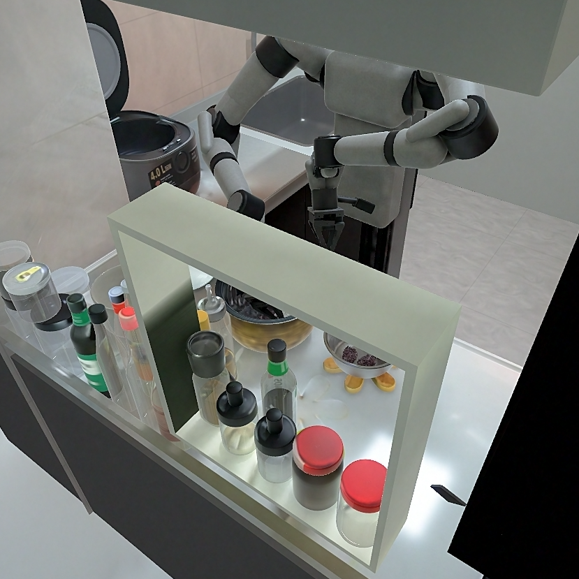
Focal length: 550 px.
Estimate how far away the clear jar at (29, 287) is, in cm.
108.2
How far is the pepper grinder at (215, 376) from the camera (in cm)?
84.7
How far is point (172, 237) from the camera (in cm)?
61.3
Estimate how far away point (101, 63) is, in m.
1.576
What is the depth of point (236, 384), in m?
0.816
